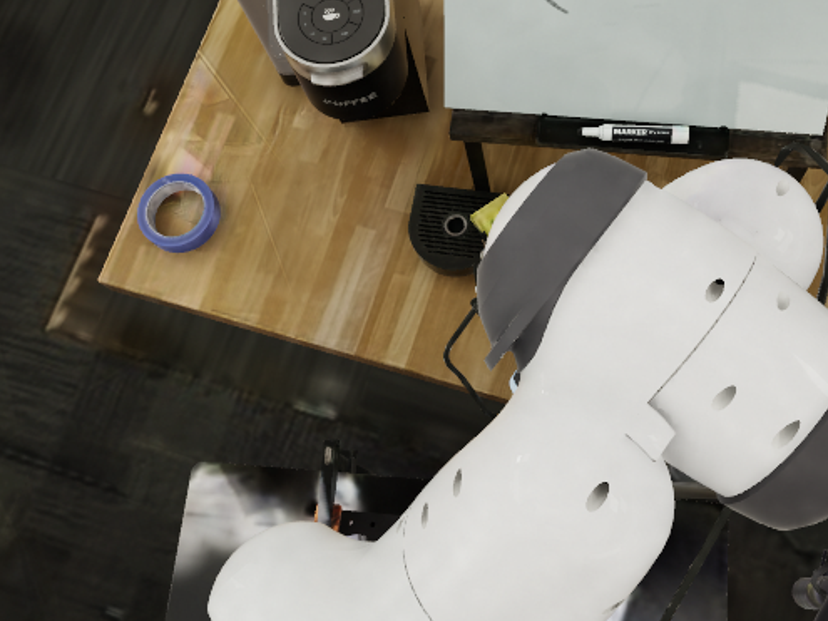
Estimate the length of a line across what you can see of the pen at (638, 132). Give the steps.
Physical size ≈ 9.9 cm
Opposite edges: (577, 131), (672, 134)
Size in the image = sqrt((672 - 577)^2 + (134 - 131)^2) = 95 px
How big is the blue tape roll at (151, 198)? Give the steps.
Physical size ≈ 10.3 cm
Opposite edges: (150, 240), (207, 184)
Size in the image = sqrt((207 - 150)^2 + (240 - 184)^2) = 80 px
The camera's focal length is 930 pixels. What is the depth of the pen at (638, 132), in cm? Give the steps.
Depth = focal length * physical size / size in the image = 930 * 9.9 / 95 = 96.9 cm
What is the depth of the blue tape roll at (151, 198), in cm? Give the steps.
Depth = focal length * physical size / size in the image = 930 * 10.3 / 80 = 119.7 cm
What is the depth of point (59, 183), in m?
2.112
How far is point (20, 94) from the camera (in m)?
2.192
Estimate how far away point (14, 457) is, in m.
1.933
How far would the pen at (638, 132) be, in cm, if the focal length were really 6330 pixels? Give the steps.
Depth = focal length * physical size / size in the image = 6330 * 9.9 / 95 = 659.7 cm
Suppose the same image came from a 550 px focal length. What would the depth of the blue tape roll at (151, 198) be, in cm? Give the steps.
Depth = focal length * physical size / size in the image = 550 * 10.3 / 80 = 70.8 cm
